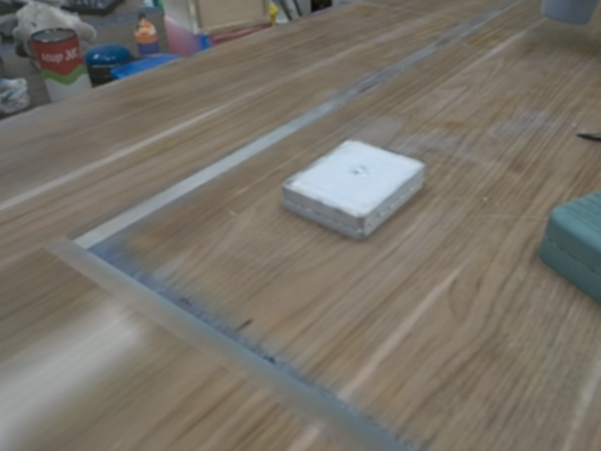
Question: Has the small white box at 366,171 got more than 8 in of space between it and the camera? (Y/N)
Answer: Y.

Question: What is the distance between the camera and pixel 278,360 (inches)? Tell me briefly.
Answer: The z-distance from the camera to pixel 278,360 is 12.3 in.

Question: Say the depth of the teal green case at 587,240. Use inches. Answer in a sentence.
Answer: The teal green case at 587,240 is at a depth of 13.0 in.

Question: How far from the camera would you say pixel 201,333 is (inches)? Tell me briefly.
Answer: Pixel 201,333 is at a depth of 13.1 in.

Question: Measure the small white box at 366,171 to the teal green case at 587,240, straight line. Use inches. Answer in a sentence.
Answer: The segment joining the small white box at 366,171 and the teal green case at 587,240 has a length of 7.1 in.

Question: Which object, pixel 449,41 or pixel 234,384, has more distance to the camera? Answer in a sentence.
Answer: Of pixel 449,41 and pixel 234,384, the more distant from the viewpoint is pixel 449,41.

